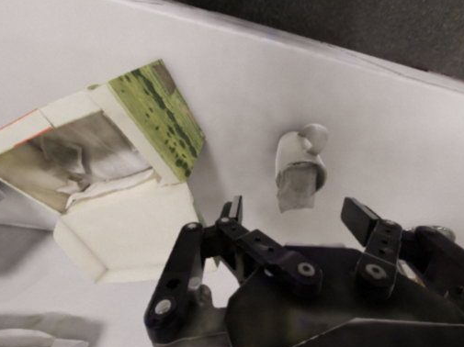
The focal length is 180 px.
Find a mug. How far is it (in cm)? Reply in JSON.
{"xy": [298, 152], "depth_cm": 25.1}
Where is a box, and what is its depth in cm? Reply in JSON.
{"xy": [132, 231], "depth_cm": 29.8}
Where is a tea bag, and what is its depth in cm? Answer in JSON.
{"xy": [296, 176], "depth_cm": 24.7}
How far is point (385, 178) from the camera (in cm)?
38.6
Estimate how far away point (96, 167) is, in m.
0.30
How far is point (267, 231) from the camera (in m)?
0.53
